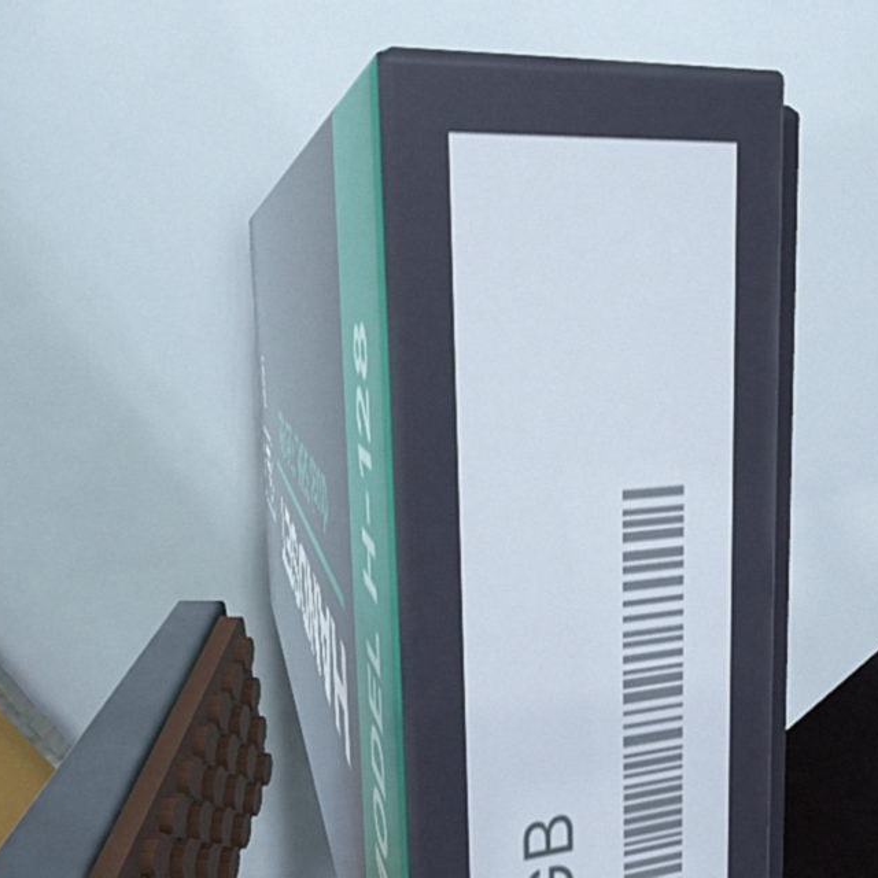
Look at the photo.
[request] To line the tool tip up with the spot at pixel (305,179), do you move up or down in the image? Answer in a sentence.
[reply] To be aimed dead at the spot at pixel (305,179), I should move in my camera view up.
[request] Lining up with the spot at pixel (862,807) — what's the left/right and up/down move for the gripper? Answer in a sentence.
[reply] Centering the claw on the spot at pixel (862,807) means moving it 13.6 centimetres right and 28.3 centimetres down.
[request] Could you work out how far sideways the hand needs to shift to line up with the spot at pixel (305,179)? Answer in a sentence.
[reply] Measured left/right from the fingertips, the spot at pixel (305,179) sits 3.5 centimetres left.
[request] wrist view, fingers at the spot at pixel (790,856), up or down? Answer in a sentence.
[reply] The gripper, to aim squarely at the spot at pixel (790,856), must move in the image down.
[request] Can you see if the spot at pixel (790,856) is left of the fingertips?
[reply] nope
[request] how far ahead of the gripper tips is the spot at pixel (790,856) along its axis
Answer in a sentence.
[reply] The along-axis distance from the fingertips to the spot at pixel (790,856) works out to 26.7 centimetres.
